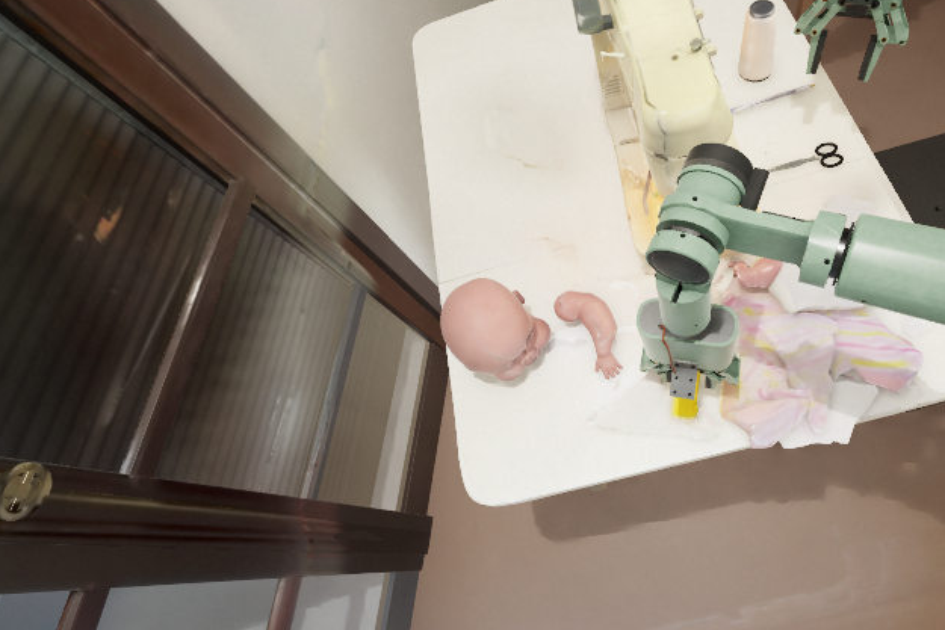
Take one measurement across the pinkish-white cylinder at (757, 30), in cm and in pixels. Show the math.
Physical span ≈ 12.9 cm
Opposite edges: (754, 82), (760, 0)
Apparent span = √((760 - 754)² + (82 - 0)²) = 82 px
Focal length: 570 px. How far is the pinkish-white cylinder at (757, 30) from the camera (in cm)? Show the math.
Distance from the camera = focal length × physical span / apparent span = 570 × 12.9 / 82 = 89.7 cm
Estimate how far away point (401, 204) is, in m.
1.398
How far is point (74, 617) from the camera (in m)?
0.660
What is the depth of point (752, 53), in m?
0.895
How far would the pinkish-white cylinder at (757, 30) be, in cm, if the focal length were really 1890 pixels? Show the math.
Distance from the camera = focal length × physical span / apparent span = 1890 × 12.9 / 82 = 297.3 cm
